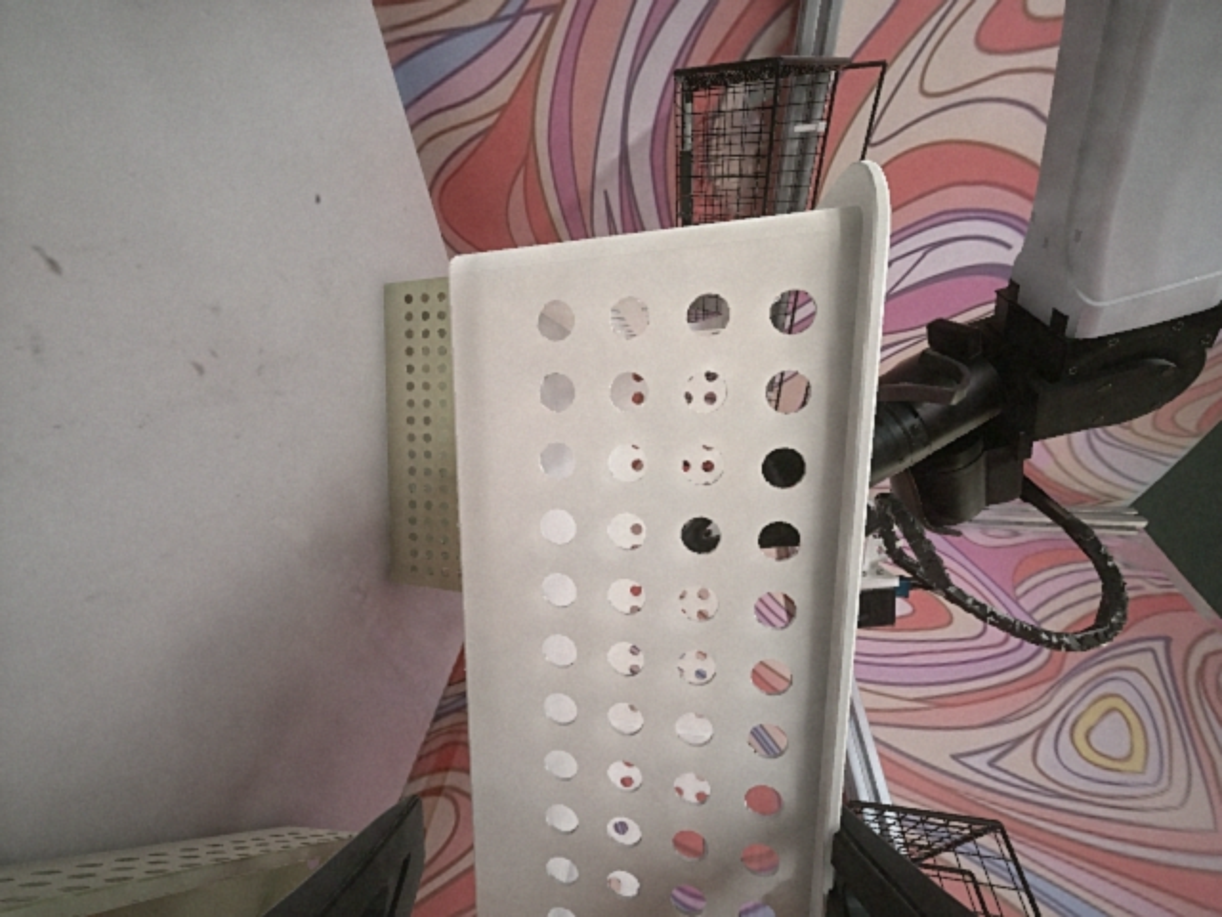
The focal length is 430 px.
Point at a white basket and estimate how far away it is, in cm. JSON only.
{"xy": [552, 579], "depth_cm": 17.4}
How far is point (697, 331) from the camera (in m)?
0.22
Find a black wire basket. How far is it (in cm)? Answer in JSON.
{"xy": [988, 826], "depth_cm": 26.1}
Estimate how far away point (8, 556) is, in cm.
16.4
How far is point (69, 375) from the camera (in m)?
0.18
